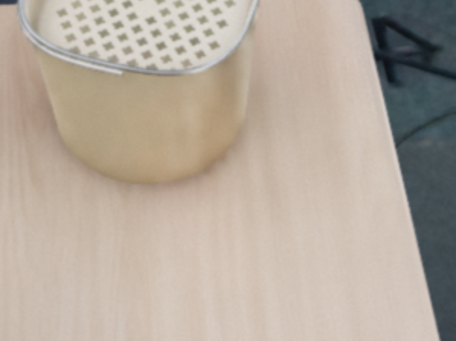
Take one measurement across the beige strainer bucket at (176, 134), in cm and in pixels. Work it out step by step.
Physical size ~ 13.0 cm
Edge pixels: (47, 88), (246, 95)
Size in pixels = sqrt((246 - 47)**2 + (95 - 88)**2) = 199 px
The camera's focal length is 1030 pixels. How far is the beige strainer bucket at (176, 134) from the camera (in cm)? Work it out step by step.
Depth = focal length * physical size / size in pixels = 1030 * 13.0 / 199 = 67.3 cm
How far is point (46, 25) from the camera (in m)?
0.66
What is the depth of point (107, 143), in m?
0.67
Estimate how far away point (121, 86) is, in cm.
61.3
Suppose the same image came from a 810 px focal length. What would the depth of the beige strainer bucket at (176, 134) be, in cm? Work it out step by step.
Depth = focal length * physical size / size in pixels = 810 * 13.0 / 199 = 52.9 cm
